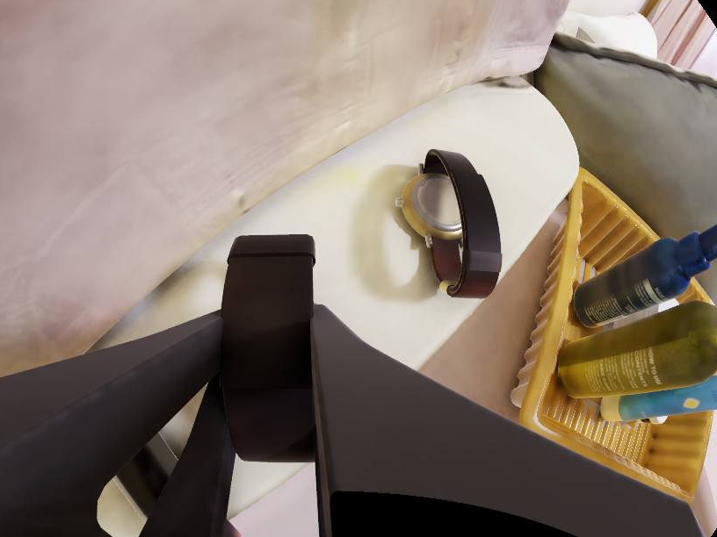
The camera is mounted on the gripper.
Under 10 in from my fingertips to the green spray bottle at (629,348)? (Y/N)
Y.
The blue spray bottle at (626,289) is on the left or the right of the end effector?
Right.
In the direction the fingers point, how far is the blue spray bottle at (626,289) ahead of the jaws? Report lengths in inches.
2.7 in.
